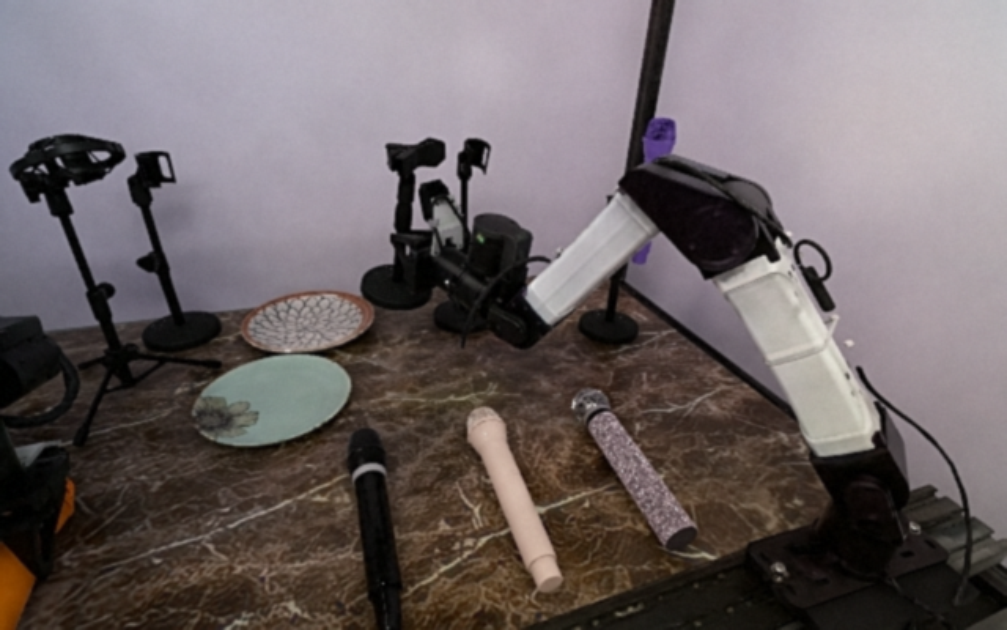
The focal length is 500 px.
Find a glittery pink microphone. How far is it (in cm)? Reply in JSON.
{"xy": [652, 504], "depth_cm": 52.8}
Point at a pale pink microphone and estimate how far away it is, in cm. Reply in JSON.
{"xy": [540, 566], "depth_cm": 46.6}
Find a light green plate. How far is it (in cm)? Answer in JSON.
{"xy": [284, 399], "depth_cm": 69.6}
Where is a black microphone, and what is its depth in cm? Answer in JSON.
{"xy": [378, 512], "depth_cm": 50.0}
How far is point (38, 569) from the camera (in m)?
0.436
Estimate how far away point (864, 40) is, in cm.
62.3
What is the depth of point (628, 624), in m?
0.447
